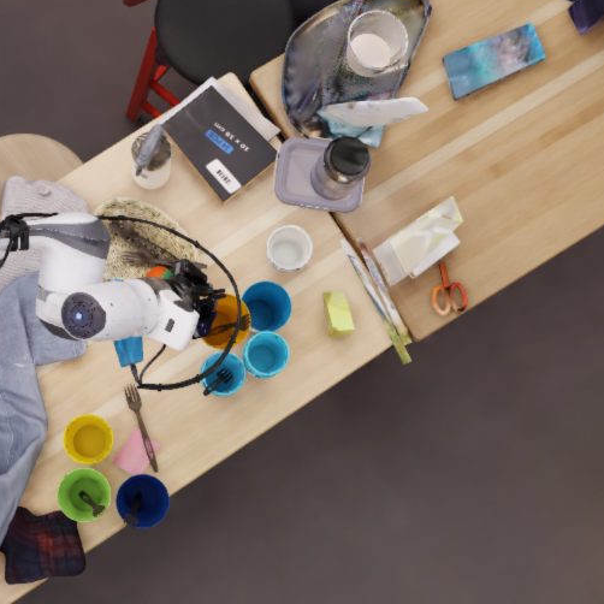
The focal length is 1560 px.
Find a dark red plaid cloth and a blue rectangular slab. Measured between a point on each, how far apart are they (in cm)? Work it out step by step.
Dark red plaid cloth: pixel (31, 534), depth: about 274.7 cm
Blue rectangular slab: pixel (480, 60), depth: about 296.7 cm
Difference across the image: about 119.1 cm
Depth difference = 296.7 - 274.7 = 22.0 cm
Total distance = sqrt(difference across the image^2 + depth difference^2) = sqrt(119.1^2 + 22.0^2) = 121.1 cm
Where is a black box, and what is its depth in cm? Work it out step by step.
Position in the image: (218, 128)
Edge pixels: (189, 103), (251, 181)
Size in pixels = sqrt((251 - 189)^2 + (181 - 103)^2) = 100 px
Real size: about 18.6 cm
Distance = focal length * real size / size in pixels = 1560 * 18.6 / 100 = 290.2 cm
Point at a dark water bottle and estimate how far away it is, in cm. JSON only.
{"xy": [330, 184], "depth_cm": 272.5}
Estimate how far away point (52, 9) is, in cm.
391.4
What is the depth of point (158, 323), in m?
2.328
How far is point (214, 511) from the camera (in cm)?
377.4
